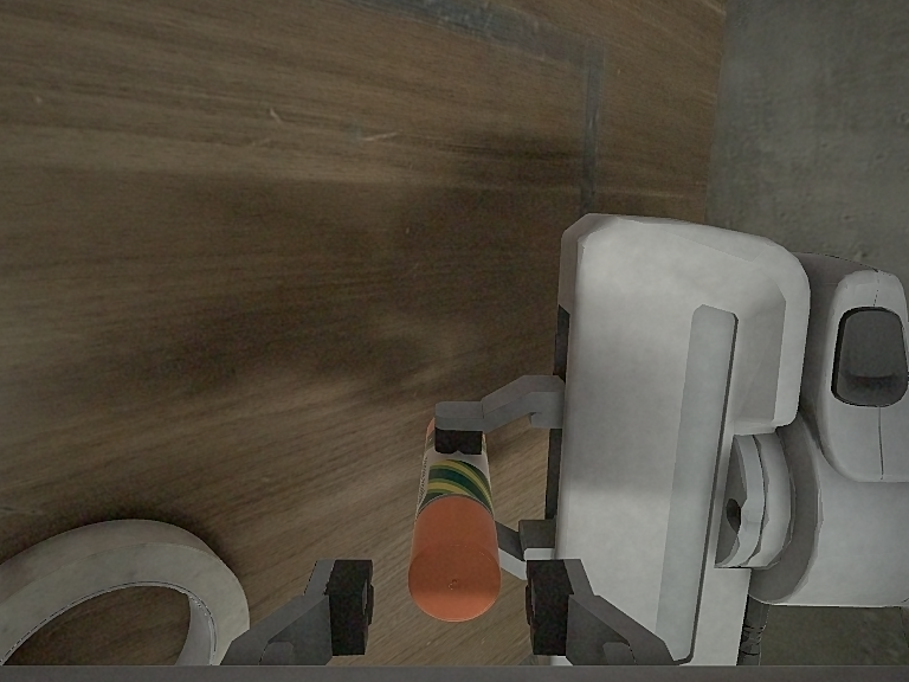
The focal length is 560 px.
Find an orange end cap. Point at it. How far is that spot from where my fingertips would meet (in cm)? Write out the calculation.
Where the fingertips would meet: pixel (449, 577), depth ≈ 15.9 cm
Orange end cap: pixel (455, 545), depth ≈ 15.4 cm
Forward = object depth - fingertip depth = 15.4 - 15.9 = -0.5 cm
Right of the fingertips ≈ 0.2 cm
Down from the fingertips ≈ -1.1 cm
Straight-line distance = sqrt(forward^2 + right^2 + down^2) = sqrt((-0.5)^2 + 0.2^2 + (-1.1)^2) = 1.2 cm
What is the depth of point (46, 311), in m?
0.202
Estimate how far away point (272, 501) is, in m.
0.282
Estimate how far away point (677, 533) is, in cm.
20.9
